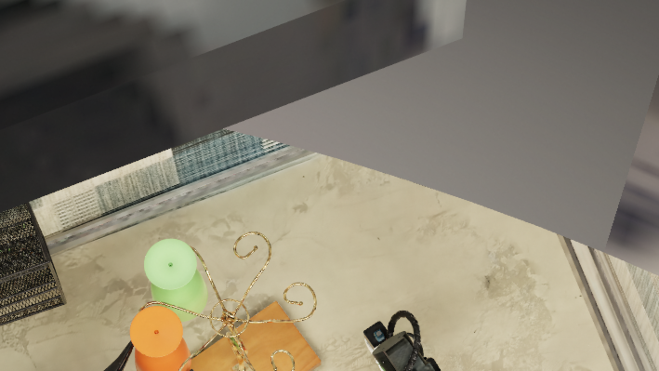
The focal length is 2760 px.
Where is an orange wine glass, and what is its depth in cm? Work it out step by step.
Position in the image: (166, 349)
Opposite edges: (134, 351), (185, 342)
Apparent size = sqrt((185 - 134)**2 + (351 - 342)**2) = 52 px
Real size ~ 7.6 cm
Distance from the camera = focal length * real size / apparent size = 2760 * 7.6 / 52 = 403.4 cm
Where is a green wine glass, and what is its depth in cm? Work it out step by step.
Position in the image: (182, 276)
Opposite edges: (150, 284), (199, 271)
Apparent size = sqrt((199 - 150)**2 + (284 - 271)**2) = 51 px
Real size ~ 7.4 cm
Distance from the camera = focal length * real size / apparent size = 2760 * 7.4 / 51 = 400.5 cm
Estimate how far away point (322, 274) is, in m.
4.284
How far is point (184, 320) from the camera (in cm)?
408.8
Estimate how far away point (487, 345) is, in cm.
425.3
